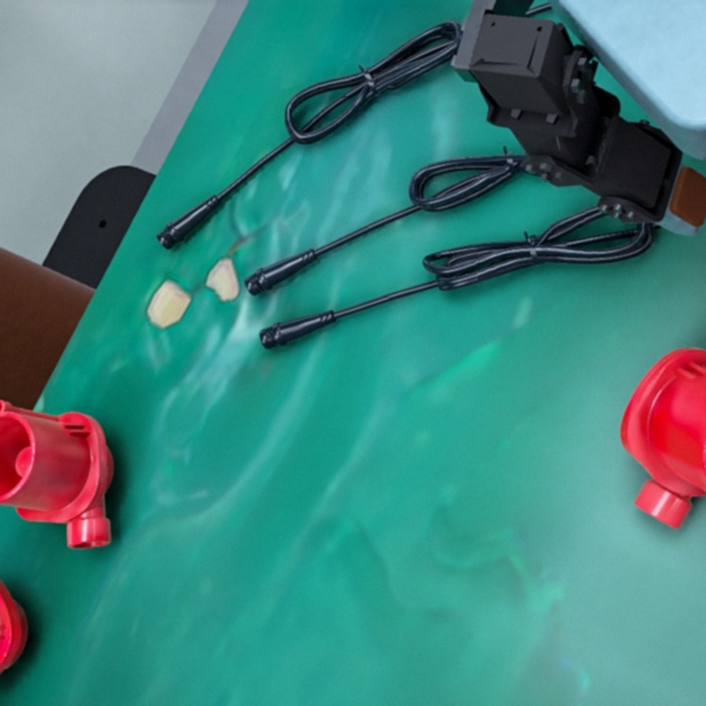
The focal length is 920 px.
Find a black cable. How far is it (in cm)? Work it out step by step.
Location: (393, 63)
Edge pixels: (288, 102), (315, 142)
Span in the image = sqrt((315 - 288)^2 + (142 - 102)^2) = 48 px
Physical span ≈ 2.6 cm
Distance from the camera = focal length * physical span / span in the image = 920 * 2.6 / 48 = 49.8 cm
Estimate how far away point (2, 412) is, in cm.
44.9
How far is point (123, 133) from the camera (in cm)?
157.8
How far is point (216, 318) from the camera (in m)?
0.500
